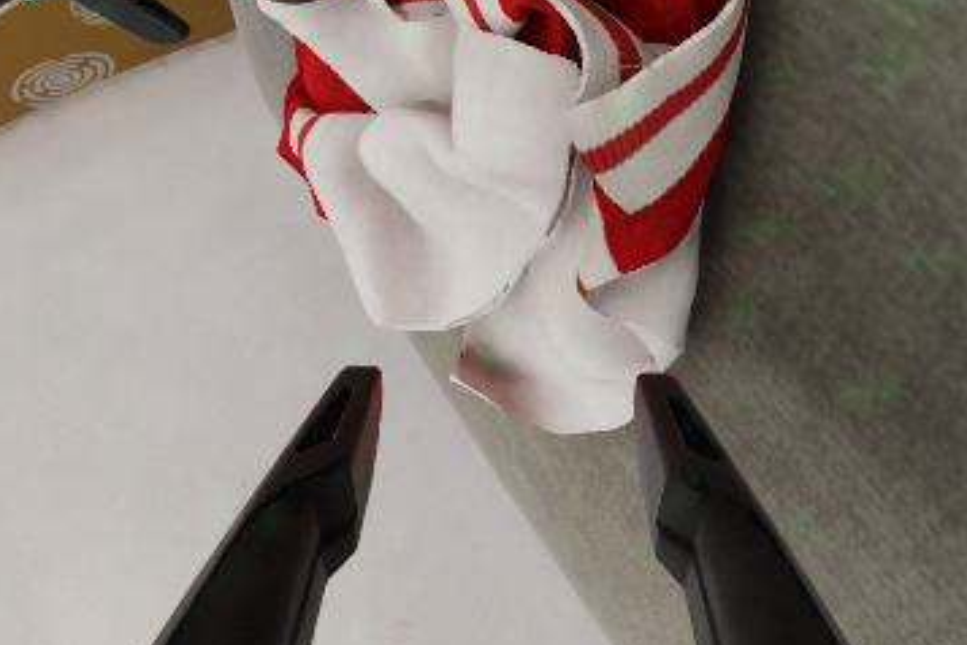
Determine the lateral and vertical displacement of the end effector required to align it with the surface at (564, 494) in the gripper's frame.
A. left by 2.3 cm, down by 11.2 cm B. right by 2.3 cm, up by 11.2 cm C. right by 2.3 cm, down by 11.2 cm D. left by 2.3 cm, up by 11.2 cm
C.
How far is the surface at (564, 494) in front of your fingers, counting only the gripper's forward direction?
A. 22.5 cm B. 13.7 cm C. 5.1 cm D. 8.3 cm
D.
